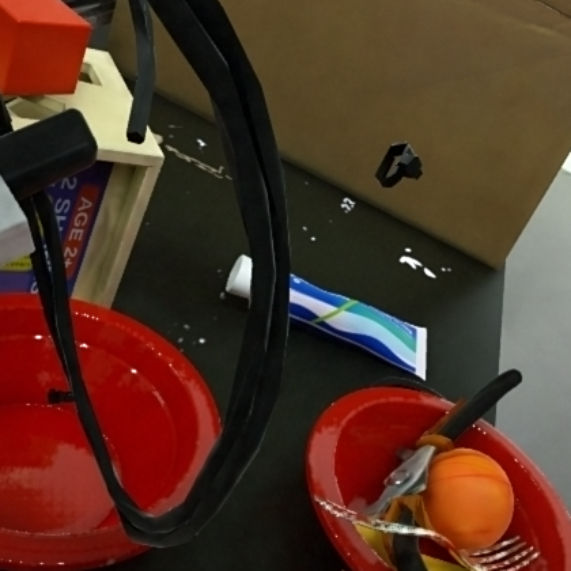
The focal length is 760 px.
As the crow flies, the blue white toothpaste tube @ (366, 324) to the red block @ (11, 59) is 12 inches.
Taking depth into account, the silver utensil @ (336, 509) and the spot at pixel (181, 385) are 5 inches apart.
The direct distance between the spot at pixel (42, 329) and the spot at pixel (358, 322) works out to 10 inches.
